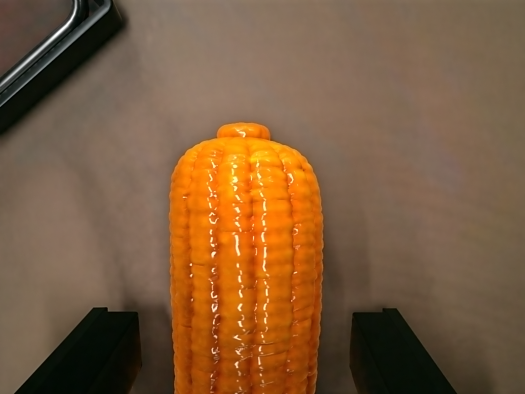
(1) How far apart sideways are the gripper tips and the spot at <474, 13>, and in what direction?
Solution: right by 0.087 m
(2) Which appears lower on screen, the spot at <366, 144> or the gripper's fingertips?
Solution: the gripper's fingertips
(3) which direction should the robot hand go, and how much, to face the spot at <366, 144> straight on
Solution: right by 0.045 m; up by 0.060 m
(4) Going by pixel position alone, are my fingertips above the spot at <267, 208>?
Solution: no
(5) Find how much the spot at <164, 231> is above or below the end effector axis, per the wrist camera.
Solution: up by 0.028 m
